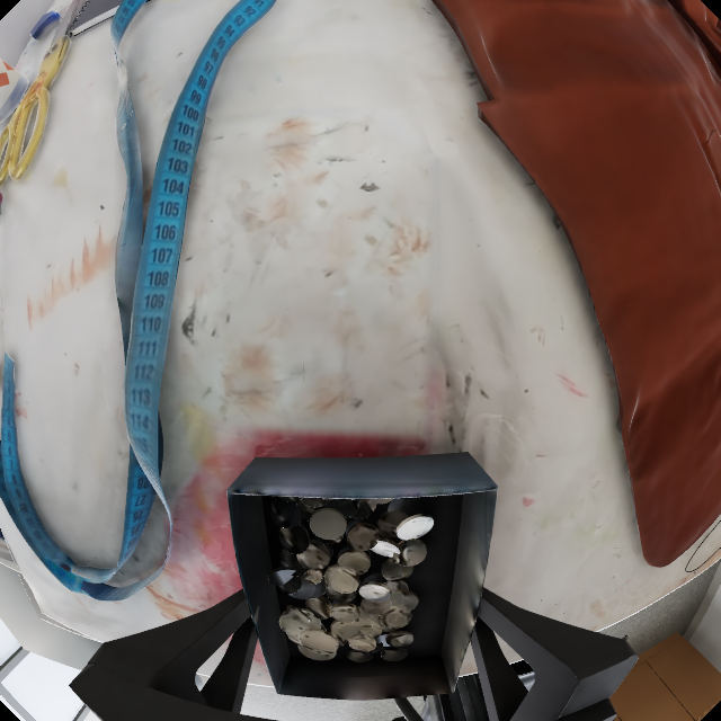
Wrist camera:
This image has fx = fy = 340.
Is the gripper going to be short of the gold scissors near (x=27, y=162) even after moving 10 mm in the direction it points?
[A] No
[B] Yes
B

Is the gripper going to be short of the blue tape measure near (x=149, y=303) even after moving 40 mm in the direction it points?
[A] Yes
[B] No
B

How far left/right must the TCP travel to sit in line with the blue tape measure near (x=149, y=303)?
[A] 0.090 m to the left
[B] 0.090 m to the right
A

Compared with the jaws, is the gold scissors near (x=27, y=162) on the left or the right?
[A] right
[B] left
B

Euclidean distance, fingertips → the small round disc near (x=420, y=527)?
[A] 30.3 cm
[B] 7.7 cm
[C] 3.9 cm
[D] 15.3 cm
C

